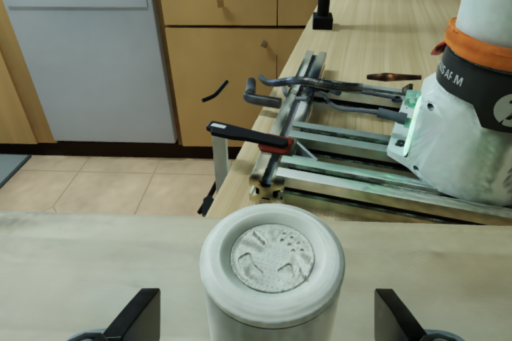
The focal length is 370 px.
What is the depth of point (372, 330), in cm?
21.6
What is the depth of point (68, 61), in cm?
158.4
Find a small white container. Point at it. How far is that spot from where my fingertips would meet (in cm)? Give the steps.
Where the fingertips would meet: pixel (265, 296), depth: about 16.0 cm
Small white container: pixel (289, 264), depth: about 12.7 cm
Ahead = object depth - fingertip depth = 12.7 - 16.0 = -3.3 cm
Right of the fingertips: about 0.8 cm
Down from the fingertips: about -2.6 cm
Total distance = sqrt(ahead^2 + right^2 + down^2) = sqrt((-3.3)^2 + 0.8^2 + (-2.6)^2) = 4.3 cm
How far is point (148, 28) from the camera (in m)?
1.498
